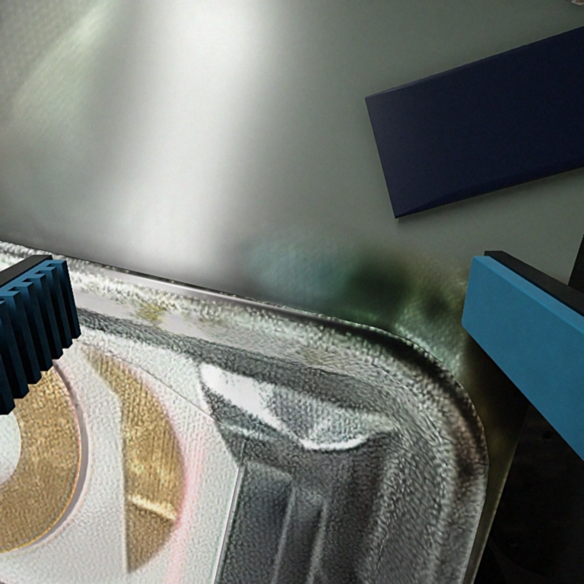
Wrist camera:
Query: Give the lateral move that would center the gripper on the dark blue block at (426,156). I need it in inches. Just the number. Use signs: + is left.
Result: -1.7
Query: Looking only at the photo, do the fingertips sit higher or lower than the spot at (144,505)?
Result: Higher.
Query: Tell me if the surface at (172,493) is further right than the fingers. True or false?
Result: False.
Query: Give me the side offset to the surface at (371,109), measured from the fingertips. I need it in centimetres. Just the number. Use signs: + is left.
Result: -2.9
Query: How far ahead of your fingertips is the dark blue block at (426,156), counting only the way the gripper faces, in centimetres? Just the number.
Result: 4.3
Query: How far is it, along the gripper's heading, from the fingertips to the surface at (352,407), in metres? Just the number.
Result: 0.028
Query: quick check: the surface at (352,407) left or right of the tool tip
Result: right
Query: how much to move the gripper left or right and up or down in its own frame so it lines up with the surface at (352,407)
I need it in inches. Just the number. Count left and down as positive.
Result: (-0.9, 2.0)
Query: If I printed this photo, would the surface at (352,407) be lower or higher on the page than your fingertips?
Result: Lower.
